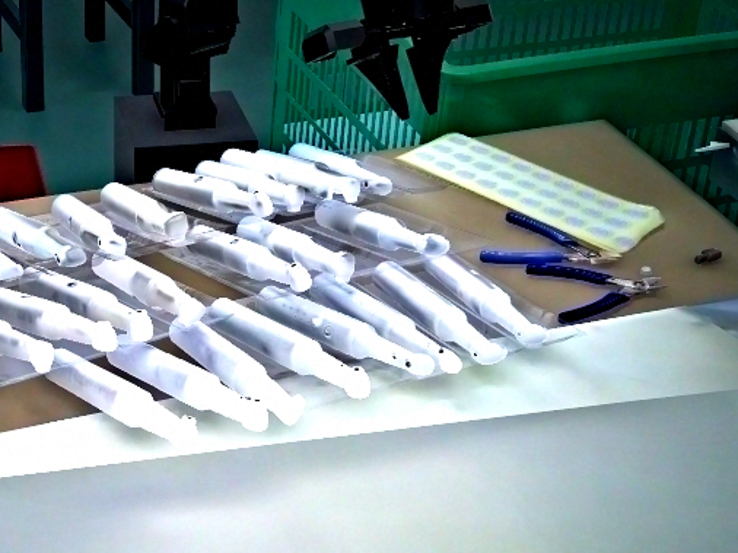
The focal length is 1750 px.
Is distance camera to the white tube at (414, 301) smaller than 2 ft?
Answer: No.
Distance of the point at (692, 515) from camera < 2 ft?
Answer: No.
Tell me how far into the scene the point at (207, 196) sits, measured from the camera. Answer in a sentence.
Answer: The distance between the camera and the point at (207, 196) comes out to 5.6 ft.
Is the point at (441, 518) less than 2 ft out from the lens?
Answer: No.
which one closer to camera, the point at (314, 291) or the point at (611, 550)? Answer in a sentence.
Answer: Checking the point at (314, 291) against the point at (611, 550), the one with less depth is the point at (611, 550).
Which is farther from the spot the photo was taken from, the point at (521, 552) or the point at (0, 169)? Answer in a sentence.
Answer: Between the point at (521, 552) and the point at (0, 169), the more distant from the lens is the point at (0, 169).
